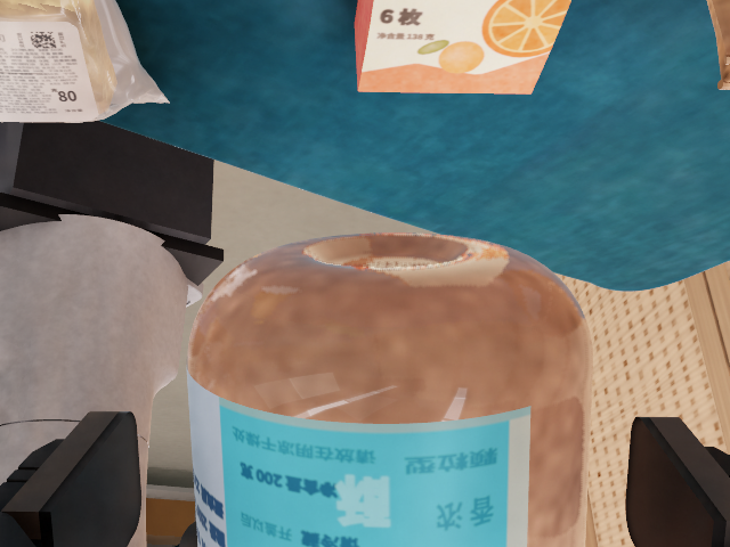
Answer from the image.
Input: Camera-wise, pixel (535, 164) or pixel (5, 136), which is closer?
Output: pixel (535, 164)
Input: pixel (504, 266) further from lens than pixel (560, 239)
Output: nope
Input: Guess how far pixel (542, 161) is from the lens. Answer in centimetres.
Output: 55.5 centimetres
Input: Let me know the depth of pixel (95, 147). Answer in centimetres.
Output: 60.2 centimetres
